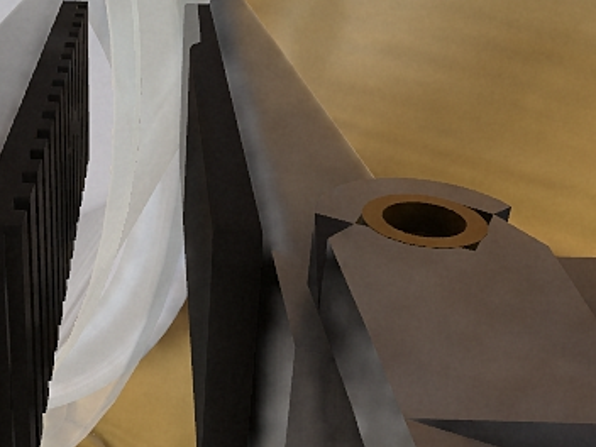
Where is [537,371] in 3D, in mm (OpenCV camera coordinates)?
(9, 5, 35)

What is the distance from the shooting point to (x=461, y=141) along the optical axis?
30.3 cm

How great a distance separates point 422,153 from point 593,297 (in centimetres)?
26.0

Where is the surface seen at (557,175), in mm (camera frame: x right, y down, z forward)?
(80, -15, 302)

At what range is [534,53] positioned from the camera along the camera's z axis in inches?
11.28

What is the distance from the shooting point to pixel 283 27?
0.30 m

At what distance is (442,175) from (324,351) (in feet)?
0.89

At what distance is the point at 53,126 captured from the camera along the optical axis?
71mm

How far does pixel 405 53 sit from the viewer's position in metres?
0.29

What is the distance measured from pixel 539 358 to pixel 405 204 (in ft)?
0.04

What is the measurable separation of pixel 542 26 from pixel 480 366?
26.3cm

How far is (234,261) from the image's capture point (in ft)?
0.18

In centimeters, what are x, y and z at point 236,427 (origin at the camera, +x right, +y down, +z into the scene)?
(-0.4, 1.3, 6.1)

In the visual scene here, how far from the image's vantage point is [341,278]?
0.04 m

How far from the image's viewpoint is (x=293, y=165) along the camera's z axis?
0.06 metres

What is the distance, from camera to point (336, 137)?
2.72 inches

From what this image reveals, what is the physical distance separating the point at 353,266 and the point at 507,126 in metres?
0.27
